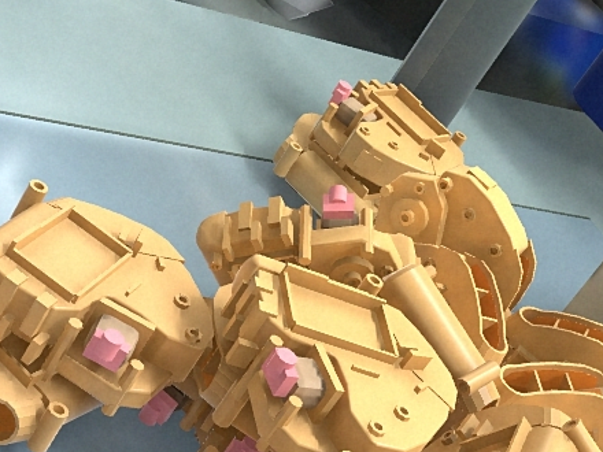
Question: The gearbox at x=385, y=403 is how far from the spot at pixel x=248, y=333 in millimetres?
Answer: around 49 mm

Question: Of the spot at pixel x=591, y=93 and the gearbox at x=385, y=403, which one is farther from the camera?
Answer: the spot at pixel x=591, y=93

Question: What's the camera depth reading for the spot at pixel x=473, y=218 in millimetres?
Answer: around 571 mm

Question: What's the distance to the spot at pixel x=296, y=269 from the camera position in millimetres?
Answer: around 446 mm

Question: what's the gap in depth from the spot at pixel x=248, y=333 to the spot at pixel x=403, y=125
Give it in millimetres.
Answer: around 242 mm

